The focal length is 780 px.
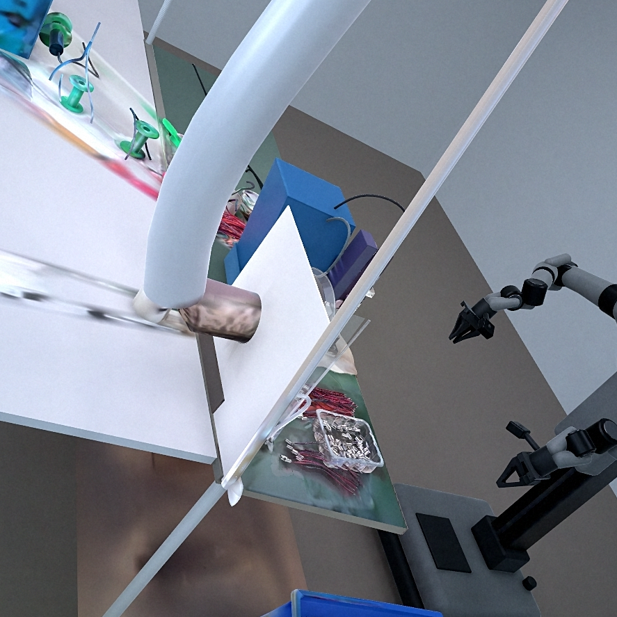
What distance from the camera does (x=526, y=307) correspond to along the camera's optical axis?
211.8 centimetres

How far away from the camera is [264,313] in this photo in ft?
4.547

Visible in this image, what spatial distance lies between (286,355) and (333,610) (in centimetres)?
75.3

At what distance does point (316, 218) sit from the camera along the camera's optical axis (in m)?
1.623

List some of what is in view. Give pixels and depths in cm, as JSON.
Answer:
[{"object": "green spool", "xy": [76, 106], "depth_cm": 198.6}, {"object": "clear plastic tray", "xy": [324, 433], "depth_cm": 152.1}]

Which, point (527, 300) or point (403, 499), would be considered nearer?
point (527, 300)

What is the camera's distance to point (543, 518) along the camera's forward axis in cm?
240.1

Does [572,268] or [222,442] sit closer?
[222,442]

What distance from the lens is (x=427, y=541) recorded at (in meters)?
2.412

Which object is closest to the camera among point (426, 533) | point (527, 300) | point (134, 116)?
point (134, 116)

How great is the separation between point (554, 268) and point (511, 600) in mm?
1054

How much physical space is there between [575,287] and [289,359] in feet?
4.272

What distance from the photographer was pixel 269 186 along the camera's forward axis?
1687 mm

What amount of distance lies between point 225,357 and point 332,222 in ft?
1.272

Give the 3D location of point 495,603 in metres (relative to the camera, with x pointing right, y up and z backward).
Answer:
(0.577, -0.909, -2.388)

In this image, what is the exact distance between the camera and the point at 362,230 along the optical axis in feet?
5.452

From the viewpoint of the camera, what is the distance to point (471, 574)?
2425mm

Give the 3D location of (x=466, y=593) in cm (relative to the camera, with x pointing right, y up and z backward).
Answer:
(47.8, -86.1, -234.5)
